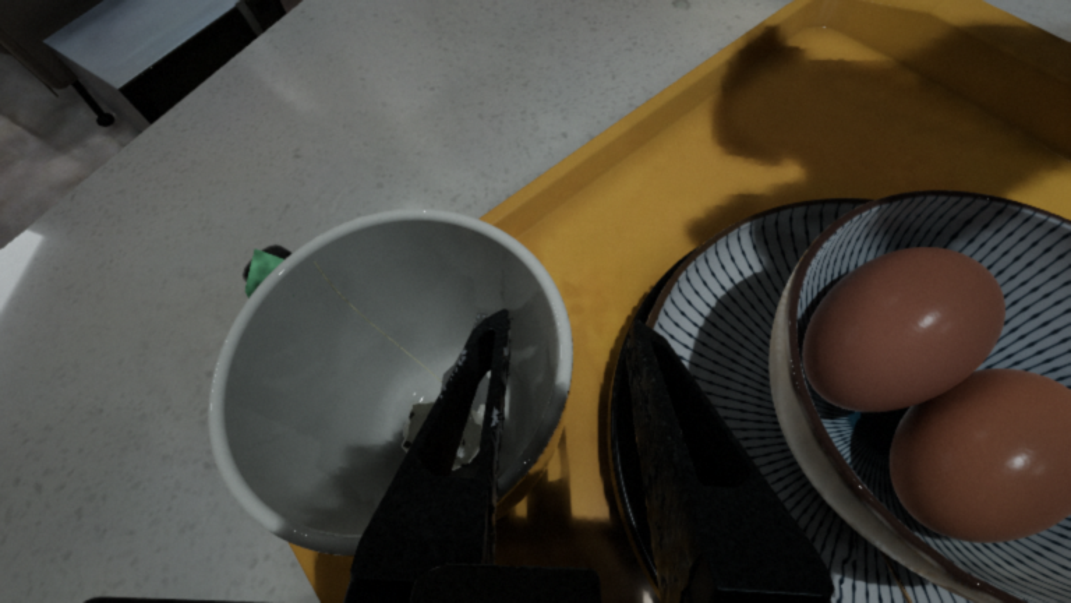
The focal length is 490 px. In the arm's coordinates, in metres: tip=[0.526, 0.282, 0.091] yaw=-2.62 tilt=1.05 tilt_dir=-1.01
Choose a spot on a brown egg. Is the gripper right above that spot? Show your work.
Brown egg: pixel (854, 334)
Where the gripper would land: (565, 372)
Gap right in the image ≈ 0.083 m
Gap up in the image ≈ 0.009 m
Image right, in the arm's axes = (cos(yaw), sin(yaw)) = (cos(-2.62), sin(-2.62)) = (-0.867, -0.498)
Image up, in the arm's axes = (-sin(yaw), cos(yaw)) = (0.498, -0.867)
Move = gap right × image right + gap up × image up = 0.083 × (-0.867, -0.498) + 0.009 × (0.498, -0.867) = (-0.067, -0.049) m
Goal = tip + move = (0.526, 0.282) + (-0.067, -0.049) = (0.459, 0.233) m
Length of the move = √((-0.067)² + (-0.049)²) = 0.083 m
Lined up (within 0.02 m)? 0.083 ≥ 0.02, so no
